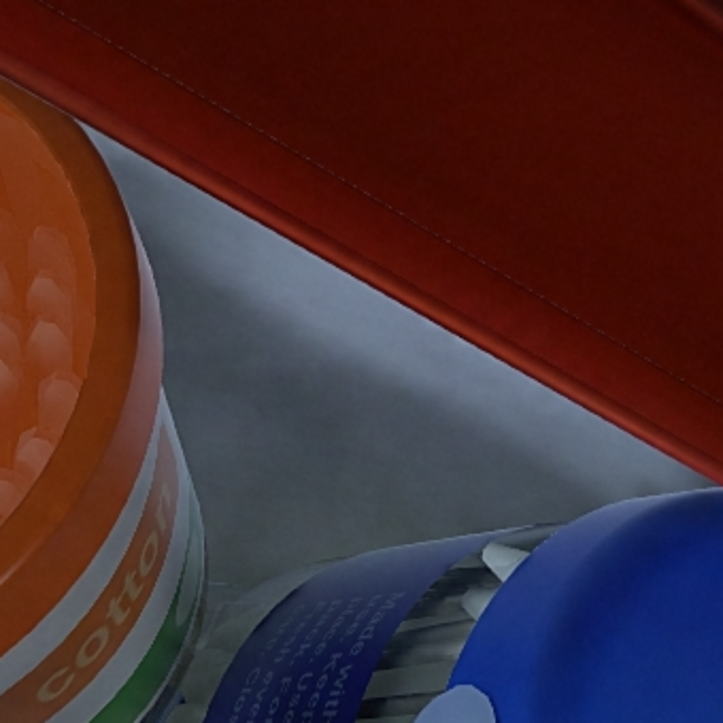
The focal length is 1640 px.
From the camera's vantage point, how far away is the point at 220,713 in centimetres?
19.7

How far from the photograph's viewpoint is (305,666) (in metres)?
0.188

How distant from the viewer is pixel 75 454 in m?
0.135

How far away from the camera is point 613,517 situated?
0.547 ft

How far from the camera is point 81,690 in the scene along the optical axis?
0.169 meters

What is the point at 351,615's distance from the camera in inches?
7.42
